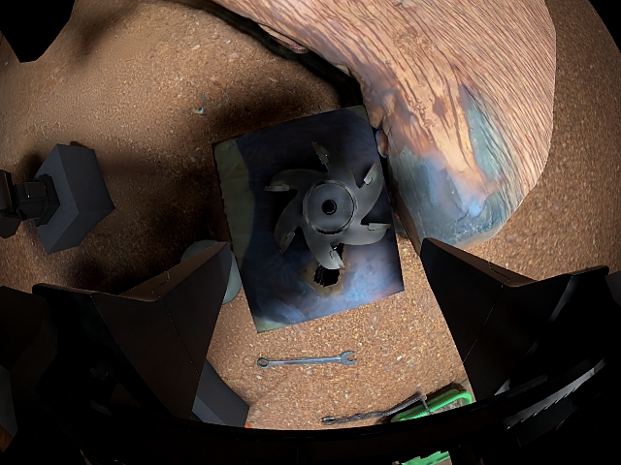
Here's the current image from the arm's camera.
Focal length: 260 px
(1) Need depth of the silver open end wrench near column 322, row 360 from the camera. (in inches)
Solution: About 16.4 inches
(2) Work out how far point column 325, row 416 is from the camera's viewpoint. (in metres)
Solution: About 0.452 metres
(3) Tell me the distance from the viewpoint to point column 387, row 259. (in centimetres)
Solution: About 16.9 centimetres
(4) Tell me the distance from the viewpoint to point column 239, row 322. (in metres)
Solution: About 0.416 metres
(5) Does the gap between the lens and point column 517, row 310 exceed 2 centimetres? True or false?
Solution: True
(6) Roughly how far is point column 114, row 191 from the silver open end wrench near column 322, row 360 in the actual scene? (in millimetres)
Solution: About 484 millimetres
